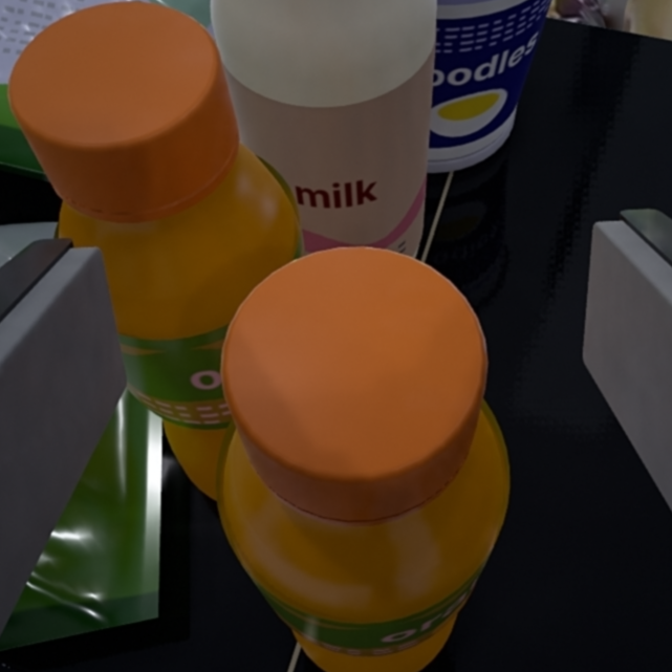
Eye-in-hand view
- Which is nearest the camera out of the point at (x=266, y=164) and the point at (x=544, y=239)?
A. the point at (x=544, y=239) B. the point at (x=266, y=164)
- B.
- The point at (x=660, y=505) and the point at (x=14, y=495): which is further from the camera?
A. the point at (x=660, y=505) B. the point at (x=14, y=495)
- A.
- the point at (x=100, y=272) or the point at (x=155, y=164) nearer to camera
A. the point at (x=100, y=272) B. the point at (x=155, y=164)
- A.
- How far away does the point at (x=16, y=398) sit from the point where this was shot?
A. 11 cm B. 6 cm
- B.
